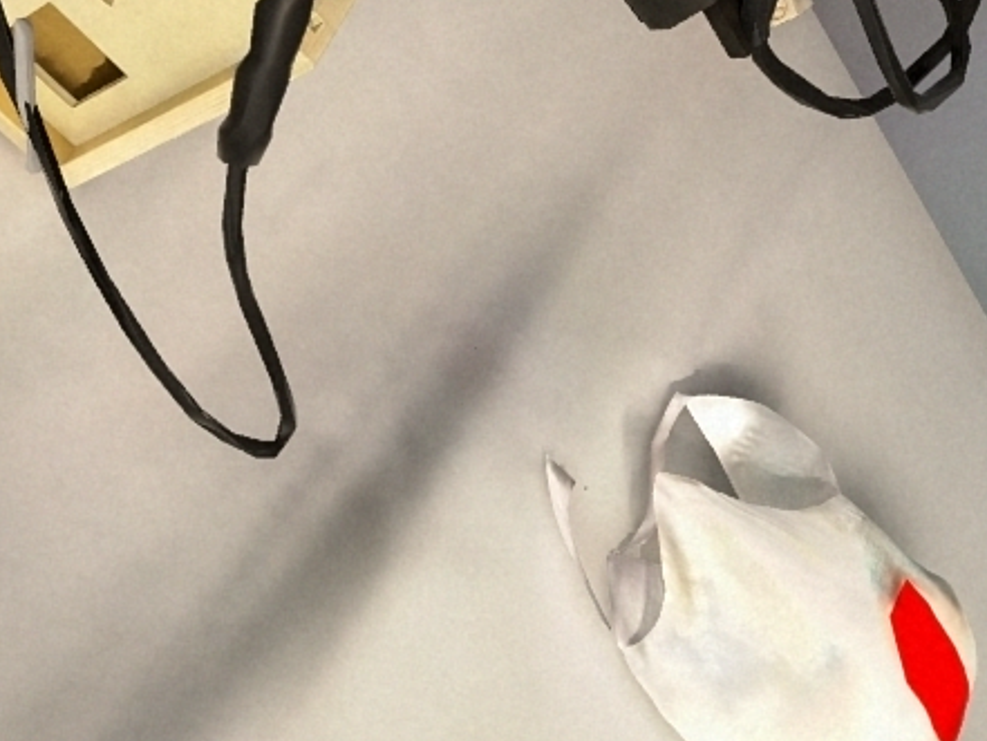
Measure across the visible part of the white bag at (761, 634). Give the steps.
Real size ≈ 15.0 cm
Edge pixels: (669, 722), (877, 525)
Apparent size = sqrt((877 - 669)^2 + (722 - 525)^2) = 286 px
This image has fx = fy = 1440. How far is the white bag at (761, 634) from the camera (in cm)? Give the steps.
Depth = focal length * real size / apparent size = 1440 * 15.0 / 286 = 75.5 cm
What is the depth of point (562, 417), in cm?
71.8
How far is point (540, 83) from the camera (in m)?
0.772
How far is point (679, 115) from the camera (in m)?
0.872
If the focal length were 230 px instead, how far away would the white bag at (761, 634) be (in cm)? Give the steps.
Depth = focal length * real size / apparent size = 230 * 15.0 / 286 = 12.1 cm
